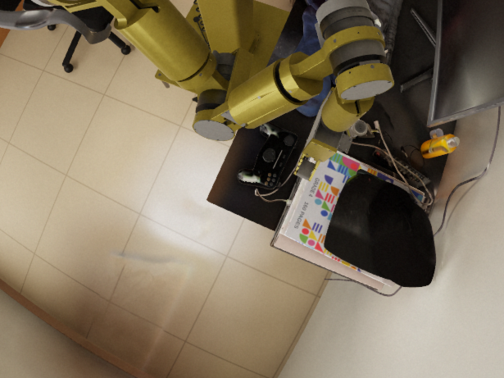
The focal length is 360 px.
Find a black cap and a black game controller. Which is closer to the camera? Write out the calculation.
Black cap: pixel (390, 230), depth ≈ 66.3 cm
Black game controller: pixel (275, 158), depth ≈ 81.7 cm
Depths: 66.3 < 81.7
Closer to the camera: black cap
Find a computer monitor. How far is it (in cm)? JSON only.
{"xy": [473, 74], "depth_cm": 59.4}
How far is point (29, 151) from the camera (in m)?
1.798
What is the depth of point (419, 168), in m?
0.805
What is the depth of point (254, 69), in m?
1.388
